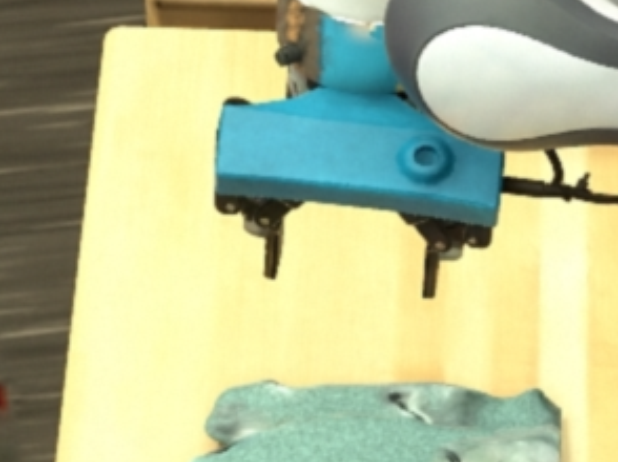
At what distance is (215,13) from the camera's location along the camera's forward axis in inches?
102.93

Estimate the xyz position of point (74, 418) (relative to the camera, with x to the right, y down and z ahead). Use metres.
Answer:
(-0.129, 0.103, 2.362)

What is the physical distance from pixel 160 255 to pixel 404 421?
19.8 cm

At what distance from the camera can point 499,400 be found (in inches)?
92.95

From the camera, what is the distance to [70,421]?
92.94 inches

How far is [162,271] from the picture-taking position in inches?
96.14

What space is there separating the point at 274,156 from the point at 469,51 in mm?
161

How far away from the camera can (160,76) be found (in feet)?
8.39

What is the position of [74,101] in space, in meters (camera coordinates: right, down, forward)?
(-0.213, -0.117, 3.907)

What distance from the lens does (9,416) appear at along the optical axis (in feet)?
11.94

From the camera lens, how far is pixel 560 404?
2369 mm

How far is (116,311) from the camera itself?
242.0 centimetres

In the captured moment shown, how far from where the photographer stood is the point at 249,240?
2.46 metres

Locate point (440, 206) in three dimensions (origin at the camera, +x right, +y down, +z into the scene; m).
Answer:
(0.062, -0.011, 2.025)

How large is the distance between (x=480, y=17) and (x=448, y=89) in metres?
0.04
